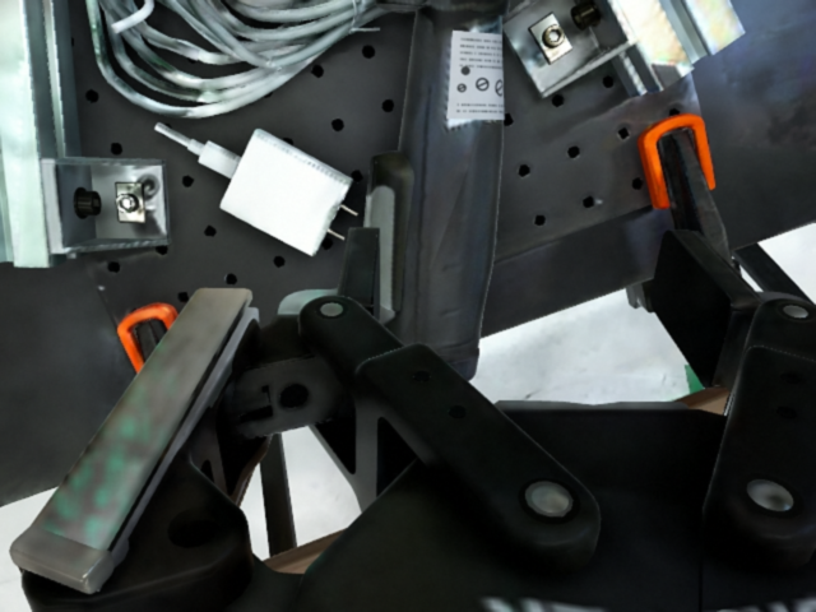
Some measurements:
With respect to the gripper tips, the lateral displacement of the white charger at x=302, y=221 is 7 cm left.
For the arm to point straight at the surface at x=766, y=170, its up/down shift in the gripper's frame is 4 cm down.
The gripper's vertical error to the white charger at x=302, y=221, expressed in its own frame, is 4 cm down.
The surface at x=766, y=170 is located 23 cm from the end effector's fingertips.
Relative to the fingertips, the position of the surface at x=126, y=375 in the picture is lower.
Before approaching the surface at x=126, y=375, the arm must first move 17 cm left and 13 cm down.
